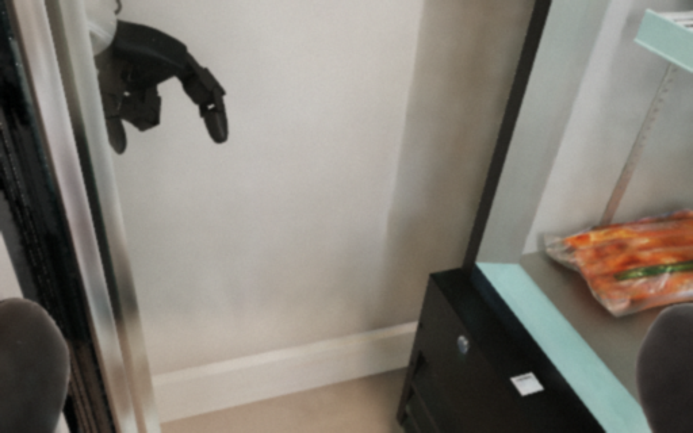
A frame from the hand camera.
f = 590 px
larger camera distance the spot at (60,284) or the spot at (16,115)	the spot at (60,284)
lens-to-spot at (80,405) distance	17.5 inches
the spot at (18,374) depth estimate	3.6 inches
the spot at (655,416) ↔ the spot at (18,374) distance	3.9 inches
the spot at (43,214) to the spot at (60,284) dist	2.2 inches
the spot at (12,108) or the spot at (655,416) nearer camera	the spot at (655,416)
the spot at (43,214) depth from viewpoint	12.9 inches
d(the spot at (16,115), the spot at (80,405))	9.8 inches
